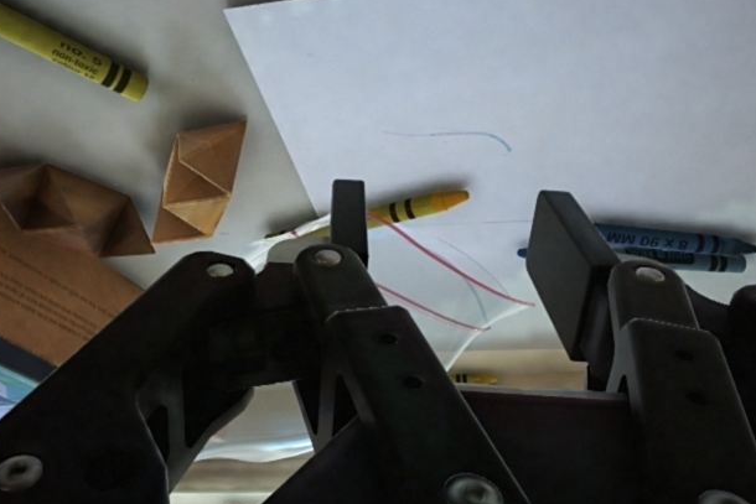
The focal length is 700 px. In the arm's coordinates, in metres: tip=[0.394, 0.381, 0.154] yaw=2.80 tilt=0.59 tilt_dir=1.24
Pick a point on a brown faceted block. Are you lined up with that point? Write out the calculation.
Brown faceted block: pixel (197, 193)
Spot straight below the gripper: (434, 45)
Gap right in the image ≈ -0.073 m
Gap up in the image ≈ -0.059 m
Image right, in the arm's axes = (cos(yaw), sin(yaw)) = (cos(2.80), sin(2.80)) = (-0.942, 0.335)
Image up, in the arm's axes = (-sin(yaw), cos(yaw)) = (-0.335, -0.942)
Move = gap right × image right + gap up × image up = -0.073 × (-0.942, 0.335) + (-0.059) × (-0.335, -0.942) = (0.089, 0.031) m
Target = tip + move = (0.394, 0.381) + (0.089, 0.031) = (0.483, 0.412) m
Length of the move = √(0.089² + 0.031²) = 0.094 m
Lined up (within 0.02 m)? 0.094 ≥ 0.02, so no
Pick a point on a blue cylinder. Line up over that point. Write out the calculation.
Blue cylinder: pixel (681, 242)
Spot straight below the gripper: (434, 45)
Gap right in the image ≈ 0.113 m
Gap up in the image ≈ -0.097 m
Image right, in the arm's axes = (cos(yaw), sin(yaw)) = (cos(2.80), sin(2.80)) = (-0.942, 0.335)
Image up, in the arm's axes = (-sin(yaw), cos(yaw)) = (-0.335, -0.942)
Move = gap right × image right + gap up × image up = 0.113 × (-0.942, 0.335) + (-0.097) × (-0.335, -0.942) = (-0.074, 0.129) m
Target = tip + move = (0.394, 0.381) + (-0.074, 0.129) = (0.320, 0.510) m
Length of the move = √((-0.074)² + 0.129²) = 0.149 m
Already lined up (within 0.02 m)? 0.149 ≥ 0.02, so no
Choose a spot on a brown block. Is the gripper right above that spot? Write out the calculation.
Brown block: pixel (108, 213)
Spot straight below the gripper: (434, 45)
Gap right in the image ≈ -0.113 m
Gap up in the image ≈ -0.092 m
Image right, in the arm's axes = (cos(yaw), sin(yaw)) = (cos(2.80), sin(2.80)) = (-0.942, 0.335)
Image up, in the arm's axes = (-sin(yaw), cos(yaw)) = (-0.335, -0.942)
Move = gap right × image right + gap up × image up = -0.113 × (-0.942, 0.335) + (-0.092) × (-0.335, -0.942) = (0.137, 0.049) m
Target = tip + move = (0.394, 0.381) + (0.137, 0.049) = (0.531, 0.430) m
Length of the move = √(0.137² + 0.049²) = 0.145 m
Lined up (within 0.02 m)? 0.145 ≥ 0.02, so no
